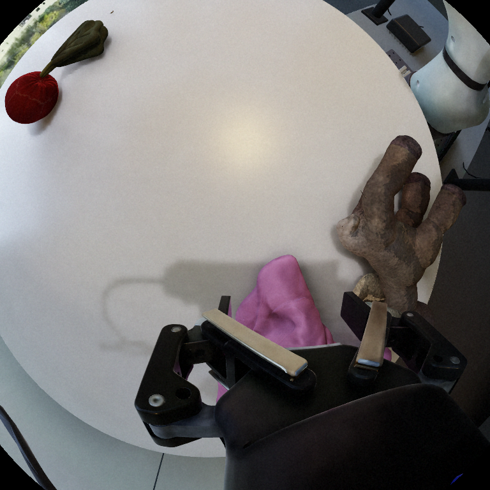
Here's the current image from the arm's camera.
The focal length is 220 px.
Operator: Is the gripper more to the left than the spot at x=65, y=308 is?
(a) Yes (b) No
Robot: (b)
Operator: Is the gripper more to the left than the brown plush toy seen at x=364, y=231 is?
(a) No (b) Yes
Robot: (b)
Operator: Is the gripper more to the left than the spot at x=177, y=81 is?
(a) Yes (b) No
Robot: (b)
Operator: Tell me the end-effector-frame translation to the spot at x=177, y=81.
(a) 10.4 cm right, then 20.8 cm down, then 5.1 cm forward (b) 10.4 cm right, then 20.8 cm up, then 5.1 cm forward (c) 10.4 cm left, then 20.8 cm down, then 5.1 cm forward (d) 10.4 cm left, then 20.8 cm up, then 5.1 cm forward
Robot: (d)
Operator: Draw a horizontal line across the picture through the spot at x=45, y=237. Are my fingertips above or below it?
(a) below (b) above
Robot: (a)
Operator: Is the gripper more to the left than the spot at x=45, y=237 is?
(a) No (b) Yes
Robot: (a)
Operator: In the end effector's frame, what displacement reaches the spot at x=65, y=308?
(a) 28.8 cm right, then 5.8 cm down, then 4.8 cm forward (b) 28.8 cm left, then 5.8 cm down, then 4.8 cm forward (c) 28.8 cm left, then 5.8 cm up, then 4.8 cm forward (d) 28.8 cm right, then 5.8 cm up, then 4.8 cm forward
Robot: (b)
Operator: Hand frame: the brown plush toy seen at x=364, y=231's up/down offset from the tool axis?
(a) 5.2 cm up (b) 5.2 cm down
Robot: (a)
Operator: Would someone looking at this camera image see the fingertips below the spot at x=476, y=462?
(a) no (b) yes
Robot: (a)
